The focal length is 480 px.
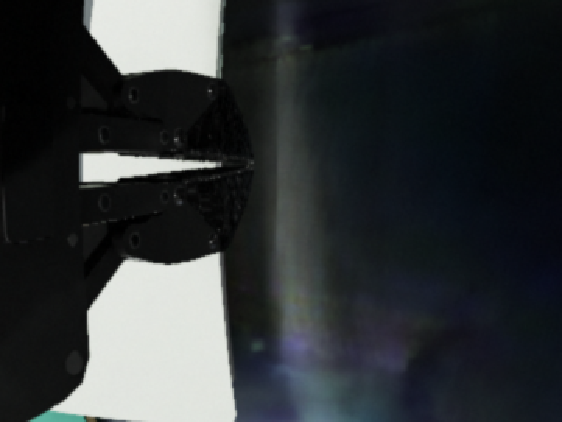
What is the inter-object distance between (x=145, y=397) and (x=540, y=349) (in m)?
0.245

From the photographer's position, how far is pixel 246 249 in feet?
0.940

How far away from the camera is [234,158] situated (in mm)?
173

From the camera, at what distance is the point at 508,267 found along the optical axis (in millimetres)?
270

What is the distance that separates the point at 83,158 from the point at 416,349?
223mm

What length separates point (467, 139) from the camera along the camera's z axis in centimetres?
26.9

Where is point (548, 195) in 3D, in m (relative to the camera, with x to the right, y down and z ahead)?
(0.167, -0.008, 0.265)

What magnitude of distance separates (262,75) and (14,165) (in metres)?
0.229

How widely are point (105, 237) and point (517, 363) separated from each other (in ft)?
0.873

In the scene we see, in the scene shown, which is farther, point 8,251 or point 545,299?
point 545,299

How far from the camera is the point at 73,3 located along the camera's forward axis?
75 mm

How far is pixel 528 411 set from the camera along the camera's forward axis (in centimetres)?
27.3

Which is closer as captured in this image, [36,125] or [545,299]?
[36,125]

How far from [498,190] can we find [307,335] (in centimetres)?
14.8

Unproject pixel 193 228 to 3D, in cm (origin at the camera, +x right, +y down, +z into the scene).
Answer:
(-2.7, 0.5, 14.6)

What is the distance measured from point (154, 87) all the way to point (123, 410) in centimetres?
19.6

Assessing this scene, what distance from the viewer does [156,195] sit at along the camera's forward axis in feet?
0.419

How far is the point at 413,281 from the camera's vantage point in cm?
27.7

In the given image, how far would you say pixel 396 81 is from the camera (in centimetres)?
27.2

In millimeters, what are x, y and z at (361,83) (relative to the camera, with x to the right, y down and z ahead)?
(47, -76, 274)
